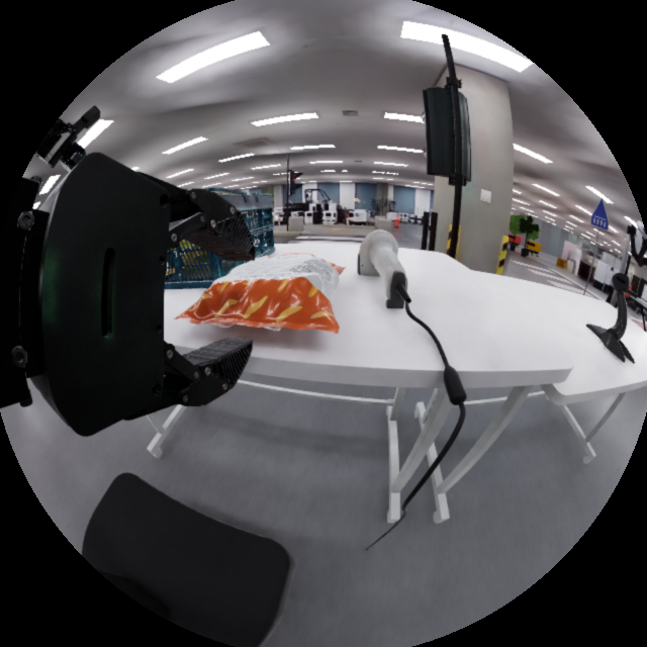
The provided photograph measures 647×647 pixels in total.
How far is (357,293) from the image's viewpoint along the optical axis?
13.01 inches

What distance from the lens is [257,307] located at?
0.677ft

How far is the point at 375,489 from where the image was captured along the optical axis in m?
0.691

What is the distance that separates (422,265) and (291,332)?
1.295 feet

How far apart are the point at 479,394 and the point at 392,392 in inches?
21.05

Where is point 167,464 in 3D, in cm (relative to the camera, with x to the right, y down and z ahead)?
(-67.7, 61.1, 70.8)

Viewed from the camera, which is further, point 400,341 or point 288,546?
point 288,546

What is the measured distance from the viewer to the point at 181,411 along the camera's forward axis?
3.007 ft

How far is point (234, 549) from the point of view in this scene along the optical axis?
12.11 inches

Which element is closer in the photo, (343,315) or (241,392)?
(343,315)

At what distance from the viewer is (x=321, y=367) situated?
195 millimetres

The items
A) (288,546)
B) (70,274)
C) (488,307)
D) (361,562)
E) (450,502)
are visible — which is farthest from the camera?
(450,502)

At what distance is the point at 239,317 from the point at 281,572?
531mm

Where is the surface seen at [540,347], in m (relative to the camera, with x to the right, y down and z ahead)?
(0.270, 0.030, 0.197)

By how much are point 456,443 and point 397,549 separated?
54.4 cm

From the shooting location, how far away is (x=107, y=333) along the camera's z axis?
1.88 inches

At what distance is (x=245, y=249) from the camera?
16.2 cm
